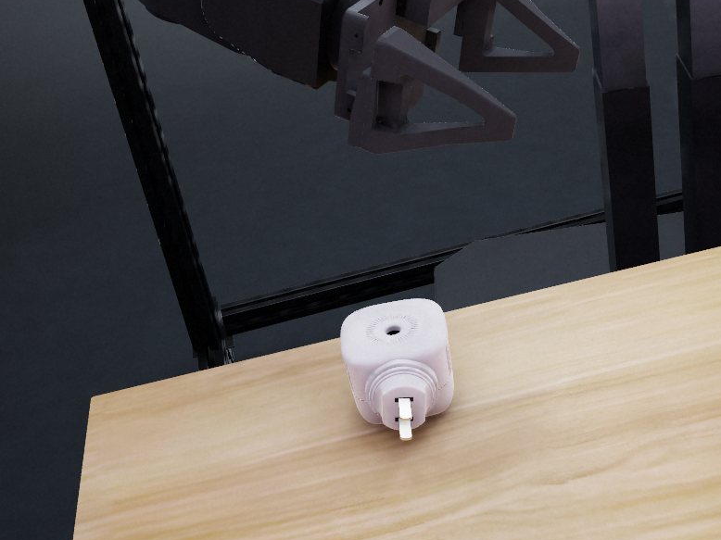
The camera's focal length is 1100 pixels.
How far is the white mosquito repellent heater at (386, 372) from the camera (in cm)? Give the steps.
True span: about 5.6 cm
Edges: (348, 379), (451, 362)
Span in the image = sqrt((451 - 348)^2 + (379 - 362)^2) = 104 px
Distance from the camera = focal length * true span / span in the image = 1100 * 5.6 / 104 = 59.2 cm
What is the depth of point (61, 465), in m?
1.711
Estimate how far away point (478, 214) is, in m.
2.222
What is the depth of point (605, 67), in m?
1.151
